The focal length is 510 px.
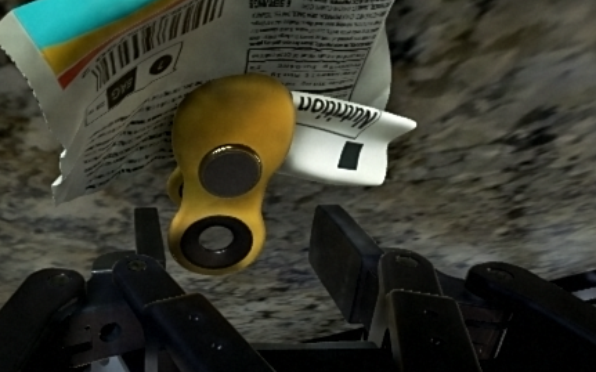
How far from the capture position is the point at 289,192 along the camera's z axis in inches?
8.30

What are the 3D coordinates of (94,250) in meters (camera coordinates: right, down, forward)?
(-0.097, 0.031, 0.230)

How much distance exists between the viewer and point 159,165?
0.177m

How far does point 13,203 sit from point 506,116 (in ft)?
0.570

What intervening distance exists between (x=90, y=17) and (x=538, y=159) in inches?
7.15

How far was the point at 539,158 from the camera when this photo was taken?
0.219 meters

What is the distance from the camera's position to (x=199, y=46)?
12.1 centimetres

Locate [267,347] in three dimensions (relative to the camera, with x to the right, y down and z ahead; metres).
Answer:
(-0.006, 0.032, 0.099)

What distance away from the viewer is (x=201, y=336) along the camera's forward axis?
0.087 metres

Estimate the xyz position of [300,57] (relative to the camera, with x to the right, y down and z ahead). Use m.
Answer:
(-0.001, -0.031, 0.136)

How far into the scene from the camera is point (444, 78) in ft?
0.549

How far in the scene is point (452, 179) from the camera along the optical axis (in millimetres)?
223

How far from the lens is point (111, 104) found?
115 millimetres

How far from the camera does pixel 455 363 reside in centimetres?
9.3

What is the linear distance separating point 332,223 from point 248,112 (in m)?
0.044
